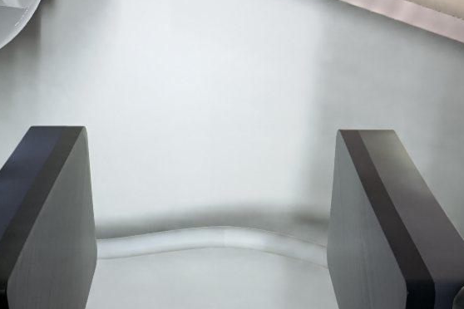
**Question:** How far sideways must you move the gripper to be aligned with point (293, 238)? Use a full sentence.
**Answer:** The horizontal offset in the image from the tool tip to point (293, 238) is 2.5 cm to the right.

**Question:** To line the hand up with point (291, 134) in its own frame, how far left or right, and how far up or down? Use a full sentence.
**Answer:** To center point (291, 134) on the tool axis, the gripper moves 2.6 cm to the right and 4.9 cm down.

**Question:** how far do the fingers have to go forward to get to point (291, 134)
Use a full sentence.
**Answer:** The remaining forward travel before the fingers are even with point (291, 134) is 14.2 cm.

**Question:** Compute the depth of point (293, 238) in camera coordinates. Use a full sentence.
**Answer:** The distance from the camera to point (293, 238) is 23.0 cm.

